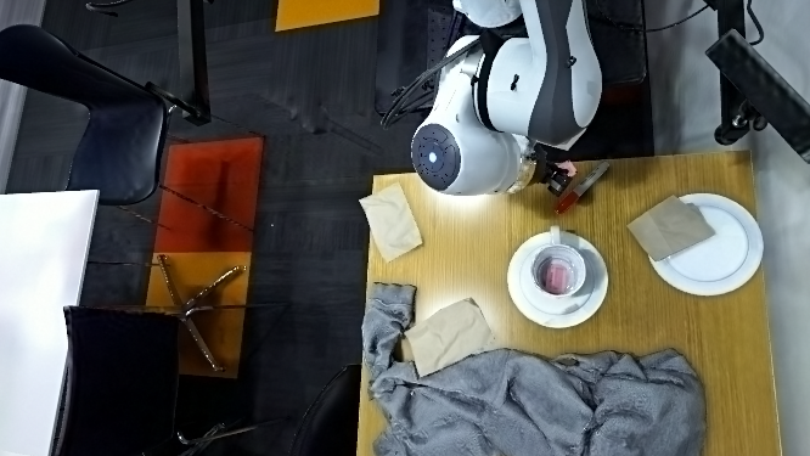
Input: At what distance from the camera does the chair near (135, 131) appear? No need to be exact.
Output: 156 cm
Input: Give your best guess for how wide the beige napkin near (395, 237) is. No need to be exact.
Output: 10 cm
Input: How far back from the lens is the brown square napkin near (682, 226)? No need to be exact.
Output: 67 cm
